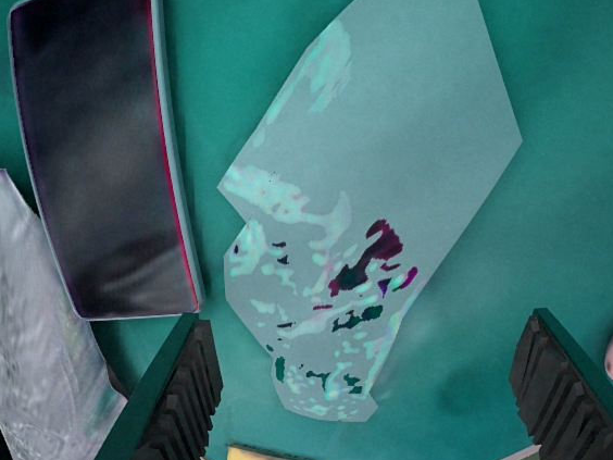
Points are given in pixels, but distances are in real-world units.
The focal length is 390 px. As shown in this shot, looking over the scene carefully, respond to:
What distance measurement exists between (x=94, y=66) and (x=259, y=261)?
0.113 meters

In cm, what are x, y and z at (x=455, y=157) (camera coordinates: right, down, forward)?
(5.8, -2.9, 14.2)

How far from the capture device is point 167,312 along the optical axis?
18.2 centimetres

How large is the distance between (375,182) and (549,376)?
0.313 feet

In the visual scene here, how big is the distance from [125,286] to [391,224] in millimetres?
128

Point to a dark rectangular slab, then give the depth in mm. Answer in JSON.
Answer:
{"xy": [141, 271], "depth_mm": 172}

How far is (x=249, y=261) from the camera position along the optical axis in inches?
6.97

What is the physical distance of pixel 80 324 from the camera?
18.6 centimetres

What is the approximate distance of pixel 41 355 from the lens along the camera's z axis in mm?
175

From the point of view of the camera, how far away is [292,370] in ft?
0.663

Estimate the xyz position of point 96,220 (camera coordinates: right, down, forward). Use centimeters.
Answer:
(-9.6, -0.5, 16.0)

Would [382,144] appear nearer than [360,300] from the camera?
Yes

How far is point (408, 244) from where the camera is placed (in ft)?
0.517

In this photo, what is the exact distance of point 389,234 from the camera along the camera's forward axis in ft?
0.510

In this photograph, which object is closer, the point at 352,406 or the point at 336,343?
the point at 336,343

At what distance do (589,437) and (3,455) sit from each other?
1.347 ft

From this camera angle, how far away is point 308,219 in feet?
0.520

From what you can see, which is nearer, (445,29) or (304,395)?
(445,29)

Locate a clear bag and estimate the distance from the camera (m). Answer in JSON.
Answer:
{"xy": [365, 185], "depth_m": 0.147}
